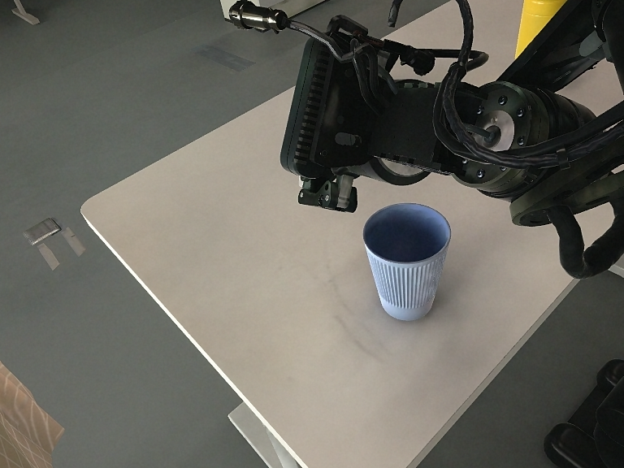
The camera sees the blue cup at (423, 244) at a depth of 50.4 cm.
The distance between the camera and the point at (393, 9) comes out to 27.5 cm.
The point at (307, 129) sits 28.1 cm from the camera.
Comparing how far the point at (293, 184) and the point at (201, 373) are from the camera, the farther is the point at (201, 373).
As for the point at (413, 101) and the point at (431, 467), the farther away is the point at (431, 467).
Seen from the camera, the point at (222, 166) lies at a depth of 76.1 cm.
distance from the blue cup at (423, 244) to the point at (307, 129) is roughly 26.3 cm
